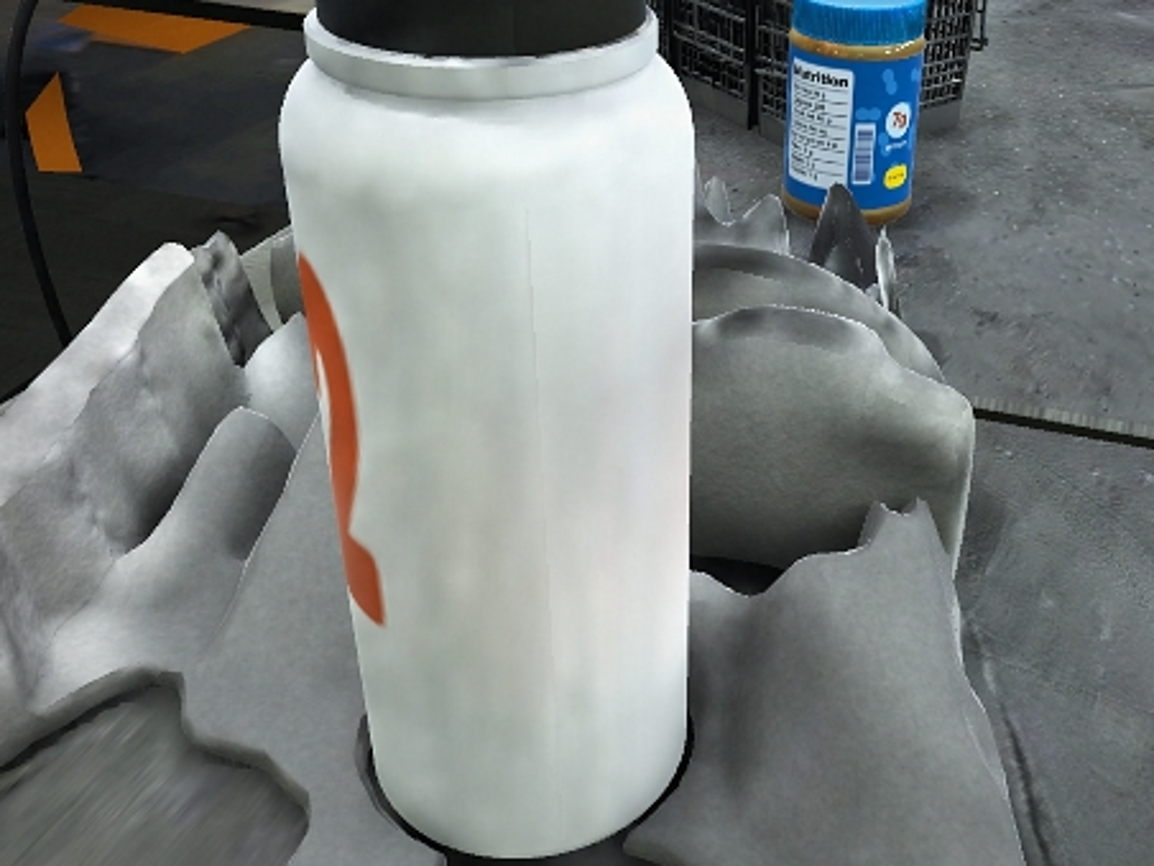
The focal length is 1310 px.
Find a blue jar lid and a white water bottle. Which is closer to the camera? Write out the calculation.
Blue jar lid: pixel (820, 3), depth ≈ 68.5 cm
White water bottle: pixel (440, 366), depth ≈ 27.4 cm
Comparison: 27.4 < 68.5
Closer to the camera: white water bottle
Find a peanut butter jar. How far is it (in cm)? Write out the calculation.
Location: (833, 98)
Edges: (786, 123), (916, 131)
Span in pixels = √((916 − 786)² + (131 − 123)²) = 130 px
True span ≈ 7.2 cm
Depth = focal length × true span / span in pixels = 1310 × 7.2 / 130 = 72.6 cm
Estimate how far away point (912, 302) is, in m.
0.666
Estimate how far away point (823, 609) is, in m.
0.385
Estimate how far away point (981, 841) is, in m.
0.350
